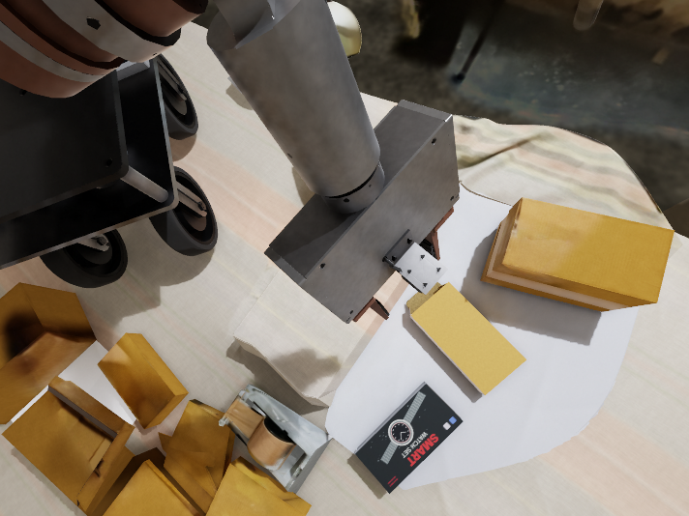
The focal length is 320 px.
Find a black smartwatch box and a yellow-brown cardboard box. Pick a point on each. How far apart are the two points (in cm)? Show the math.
Black smartwatch box: pixel (415, 439), depth ≈ 58.6 cm
Yellow-brown cardboard box: pixel (461, 330), depth ≈ 60.6 cm
Difference in the image plane ≈ 21.8 cm
Depth difference = 60.6 - 58.6 = 2.0 cm
Straight-line distance = √(difference in the image plane² + depth difference²) = √(21.8² + 2.0²) = 21.9 cm
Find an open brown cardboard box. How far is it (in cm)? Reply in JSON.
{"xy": [88, 456], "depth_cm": 62.0}
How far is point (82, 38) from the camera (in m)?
0.106
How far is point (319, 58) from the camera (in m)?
0.121
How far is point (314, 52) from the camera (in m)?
0.119
